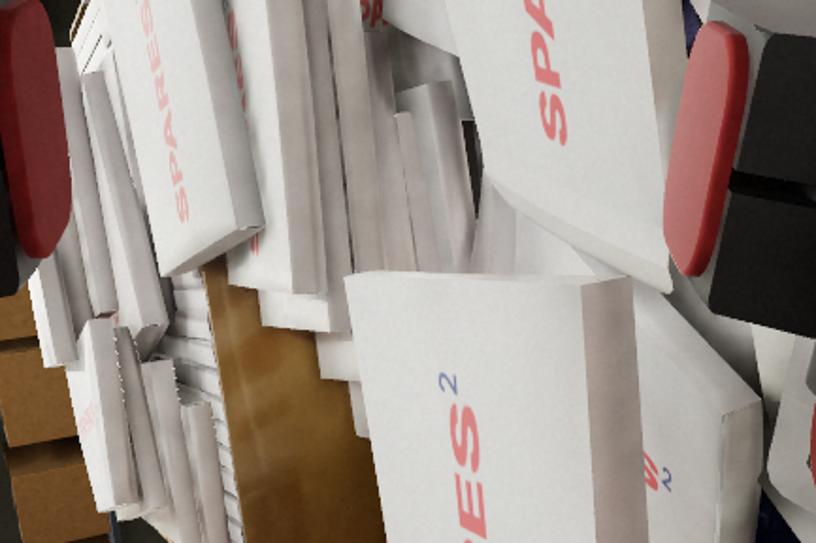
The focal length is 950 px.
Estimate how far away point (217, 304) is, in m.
0.645
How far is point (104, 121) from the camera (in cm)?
70.3
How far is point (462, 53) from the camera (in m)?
0.427
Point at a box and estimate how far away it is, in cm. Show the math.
Position in the image: (114, 164)
Edge pixels: (81, 81), (148, 357)
Apparent size = √((148 - 81)² + (357 - 81)²) = 284 px
Real size ≈ 21.0 cm
Depth = focal length × real size / apparent size = 950 × 21.0 / 284 = 70.2 cm
